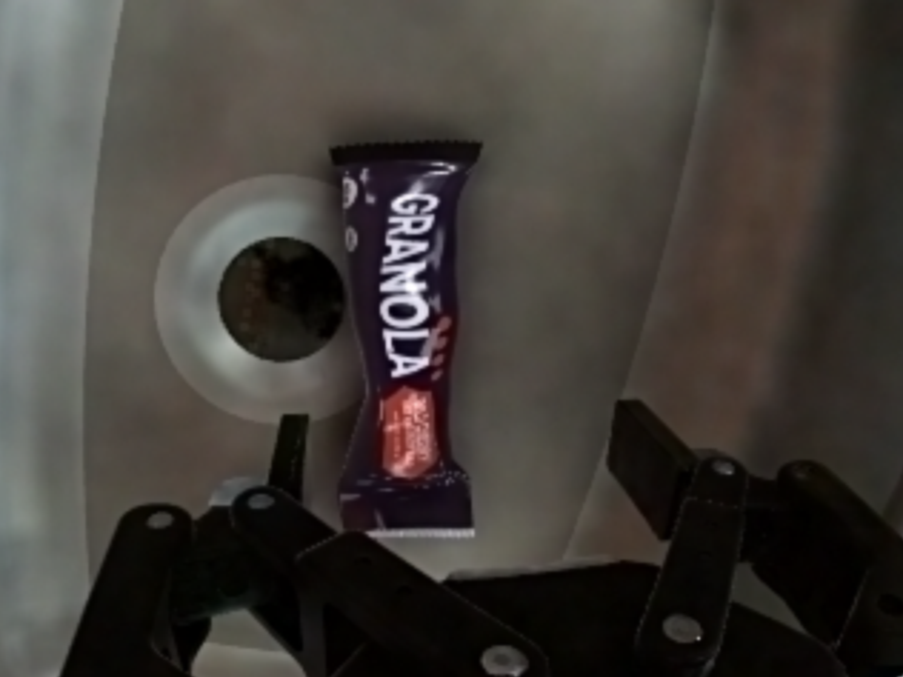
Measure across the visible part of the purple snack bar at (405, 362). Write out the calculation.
True size ~ 13.5 cm
Endpoints: (405, 142), (405, 534)
Size in the image = 534 - 142 = 392 px
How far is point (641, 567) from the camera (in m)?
0.094
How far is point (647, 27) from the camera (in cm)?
19.5
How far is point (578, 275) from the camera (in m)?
0.222
